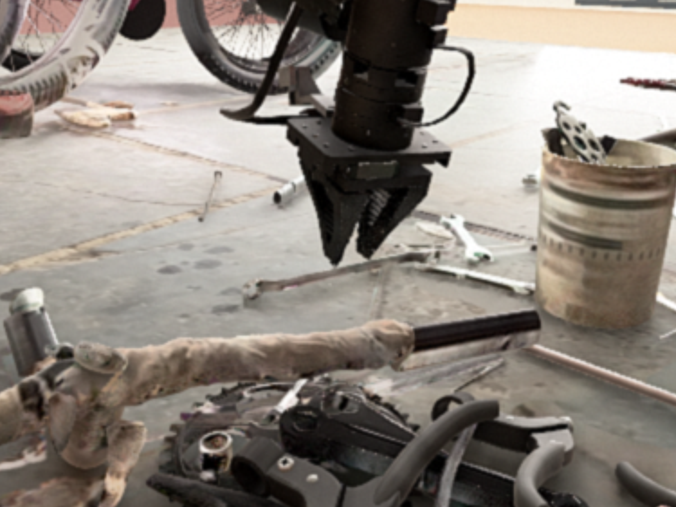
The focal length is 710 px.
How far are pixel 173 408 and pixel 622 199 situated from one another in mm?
390

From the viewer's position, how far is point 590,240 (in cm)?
60.2

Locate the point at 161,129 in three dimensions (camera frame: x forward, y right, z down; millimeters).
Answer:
(1435, -352, -249)

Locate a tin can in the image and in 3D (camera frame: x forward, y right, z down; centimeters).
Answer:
(631, 217), at (58.5, 24.6, -3.0)

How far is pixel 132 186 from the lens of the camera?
104.9 centimetres

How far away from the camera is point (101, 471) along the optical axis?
1.501ft

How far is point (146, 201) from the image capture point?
38.75 inches

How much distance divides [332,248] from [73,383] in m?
0.20

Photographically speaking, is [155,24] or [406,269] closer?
[406,269]

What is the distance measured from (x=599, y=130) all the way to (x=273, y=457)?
1.28 metres

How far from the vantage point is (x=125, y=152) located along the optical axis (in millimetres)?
1246

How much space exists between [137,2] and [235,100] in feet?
1.48

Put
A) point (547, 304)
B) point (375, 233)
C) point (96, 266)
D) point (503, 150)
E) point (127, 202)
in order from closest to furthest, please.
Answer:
point (375, 233) → point (547, 304) → point (96, 266) → point (127, 202) → point (503, 150)

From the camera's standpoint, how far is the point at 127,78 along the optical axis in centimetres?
210.5

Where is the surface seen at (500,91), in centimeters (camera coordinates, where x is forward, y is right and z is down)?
(198.2, 46.0, -45.9)

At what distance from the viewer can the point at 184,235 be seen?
2.815 ft

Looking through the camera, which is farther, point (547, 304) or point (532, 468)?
point (547, 304)

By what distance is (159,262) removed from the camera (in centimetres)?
77.9
